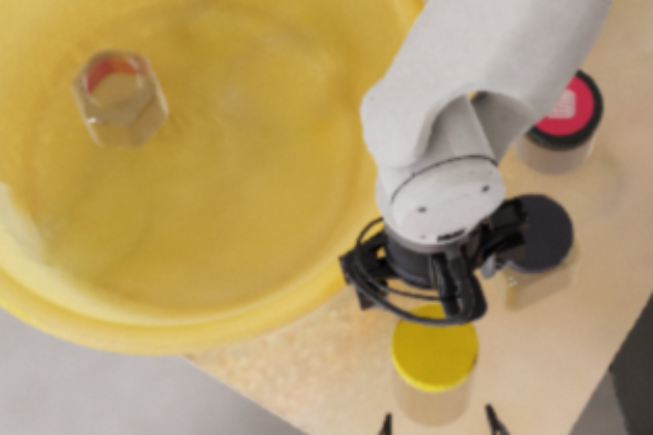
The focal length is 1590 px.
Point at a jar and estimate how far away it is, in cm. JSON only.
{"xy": [434, 404], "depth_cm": 136.0}
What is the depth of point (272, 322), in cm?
133.6
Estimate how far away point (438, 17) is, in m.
1.013
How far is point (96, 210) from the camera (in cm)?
152.5
